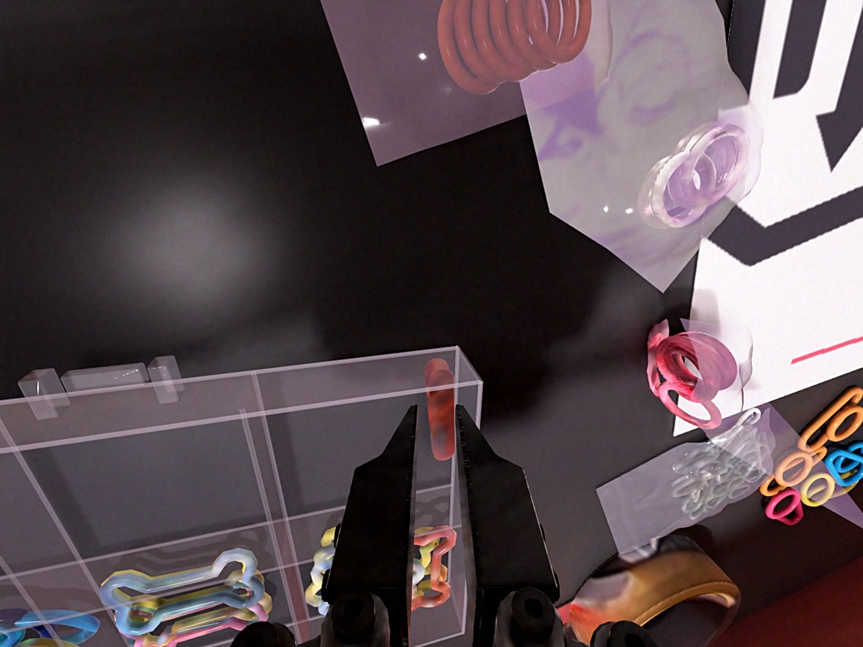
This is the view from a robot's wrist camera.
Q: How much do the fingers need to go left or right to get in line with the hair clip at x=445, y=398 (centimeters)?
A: 0.3 centimetres to the right
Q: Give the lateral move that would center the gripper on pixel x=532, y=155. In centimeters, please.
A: 2.9 centimetres to the right
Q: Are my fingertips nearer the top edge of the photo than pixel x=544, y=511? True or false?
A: true
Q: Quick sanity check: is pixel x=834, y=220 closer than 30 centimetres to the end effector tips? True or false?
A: true
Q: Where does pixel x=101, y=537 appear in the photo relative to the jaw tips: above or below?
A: below
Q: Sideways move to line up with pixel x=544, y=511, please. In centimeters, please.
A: 5.5 centimetres to the right
